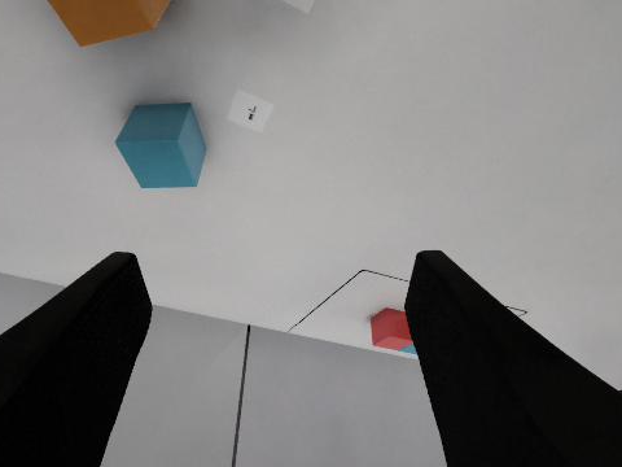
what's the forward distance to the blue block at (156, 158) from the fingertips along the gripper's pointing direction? Around 14.1 cm
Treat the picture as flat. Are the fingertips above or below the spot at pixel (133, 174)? Below
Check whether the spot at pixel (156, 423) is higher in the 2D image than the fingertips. No
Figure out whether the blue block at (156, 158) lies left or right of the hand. Left
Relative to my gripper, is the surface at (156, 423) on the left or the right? Left
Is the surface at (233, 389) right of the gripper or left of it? Left
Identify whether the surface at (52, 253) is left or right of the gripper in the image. Left
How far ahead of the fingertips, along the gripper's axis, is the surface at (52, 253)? Around 24.5 cm
